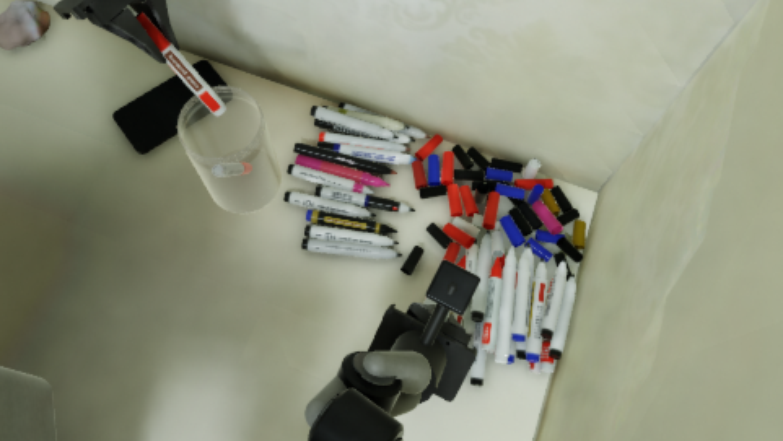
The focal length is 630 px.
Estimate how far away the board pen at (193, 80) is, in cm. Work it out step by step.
True span ≈ 9.2 cm
Edge pixels: (164, 47), (222, 113)
Apparent span = √((222 − 164)² + (113 − 47)²) = 88 px
Distance = focal length × true span ÷ apparent span = 630 × 9.2 ÷ 88 = 65.9 cm
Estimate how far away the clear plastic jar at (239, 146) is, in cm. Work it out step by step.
True span ≈ 9.5 cm
Edge pixels: (195, 168), (268, 132)
Apparent span = √((268 − 195)² + (168 − 132)²) = 81 px
Distance = focal length × true span ÷ apparent span = 630 × 9.5 ÷ 81 = 73.9 cm
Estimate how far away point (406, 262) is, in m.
0.811
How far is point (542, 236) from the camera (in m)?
0.825
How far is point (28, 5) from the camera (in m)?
0.981
